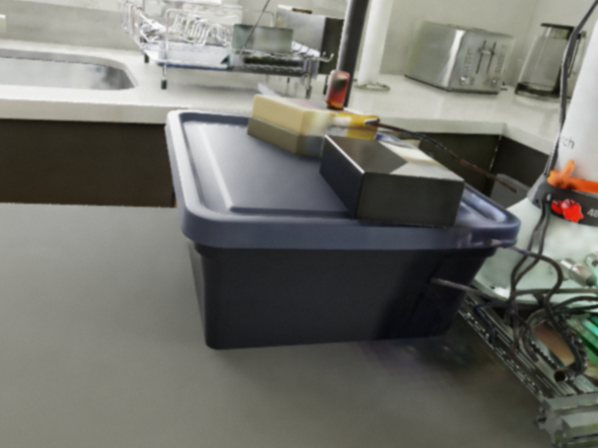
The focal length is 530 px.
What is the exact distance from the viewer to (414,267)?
57.4 centimetres

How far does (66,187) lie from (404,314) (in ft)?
2.445

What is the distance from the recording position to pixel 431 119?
1317mm

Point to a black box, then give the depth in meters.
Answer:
(419, 182), 0.505 meters

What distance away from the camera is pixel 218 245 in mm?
469

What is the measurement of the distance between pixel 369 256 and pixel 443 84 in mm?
1361

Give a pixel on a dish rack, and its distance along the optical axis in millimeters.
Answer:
(255, 58), 1237 millimeters

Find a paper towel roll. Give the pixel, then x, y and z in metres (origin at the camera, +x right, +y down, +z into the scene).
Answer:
(374, 60), at (0.222, -0.480, 1.542)

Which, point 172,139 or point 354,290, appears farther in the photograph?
point 172,139

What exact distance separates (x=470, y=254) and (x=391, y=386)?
0.167m

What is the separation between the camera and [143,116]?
3.378ft

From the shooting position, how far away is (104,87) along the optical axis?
1431 mm

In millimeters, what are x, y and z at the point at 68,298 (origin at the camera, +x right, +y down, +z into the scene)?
(-263, 85, 606)

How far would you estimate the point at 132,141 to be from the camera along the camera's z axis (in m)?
1.058

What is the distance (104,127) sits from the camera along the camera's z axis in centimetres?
102.5

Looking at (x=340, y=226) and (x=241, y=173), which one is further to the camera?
(x=241, y=173)

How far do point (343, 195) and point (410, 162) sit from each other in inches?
3.17

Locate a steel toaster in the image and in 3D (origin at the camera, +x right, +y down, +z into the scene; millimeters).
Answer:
(438, 60), at (465, -546, 1751)

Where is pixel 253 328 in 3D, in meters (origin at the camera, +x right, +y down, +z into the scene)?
(-0.048, 0.111, 0.563)

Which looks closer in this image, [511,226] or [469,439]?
[469,439]

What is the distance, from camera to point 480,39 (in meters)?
1.690
